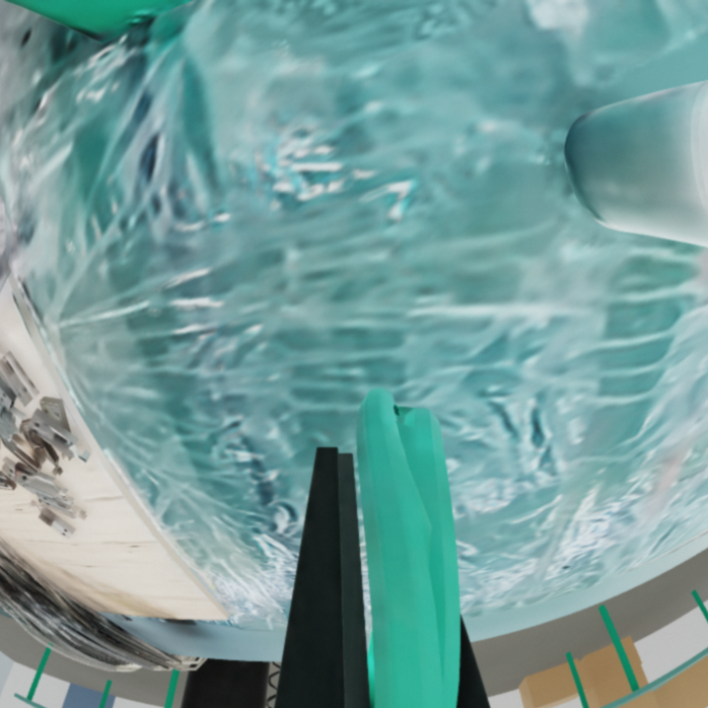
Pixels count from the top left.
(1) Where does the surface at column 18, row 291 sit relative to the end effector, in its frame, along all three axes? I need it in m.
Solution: The move is 0.15m to the left, 0.04m up and 0.07m forward.
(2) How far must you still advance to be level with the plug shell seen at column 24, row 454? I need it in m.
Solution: About 0.06m.
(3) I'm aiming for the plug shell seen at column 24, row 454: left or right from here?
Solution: Should be left.
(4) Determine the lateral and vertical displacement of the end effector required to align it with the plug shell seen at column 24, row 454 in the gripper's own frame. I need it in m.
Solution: The in-plane displacement from the gripper axis to the plug shell seen at column 24, row 454 amounts to 0.17m to the left and 0.05m down.
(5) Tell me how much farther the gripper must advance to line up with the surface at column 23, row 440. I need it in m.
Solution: About 0.06m, forward only.
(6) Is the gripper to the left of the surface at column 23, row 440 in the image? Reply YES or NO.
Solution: NO
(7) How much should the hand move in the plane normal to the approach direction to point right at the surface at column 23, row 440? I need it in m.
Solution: The alignment correction needed for the surface at column 23, row 440 in the gripper's own frame is 0.17m to the left and 0.04m down.
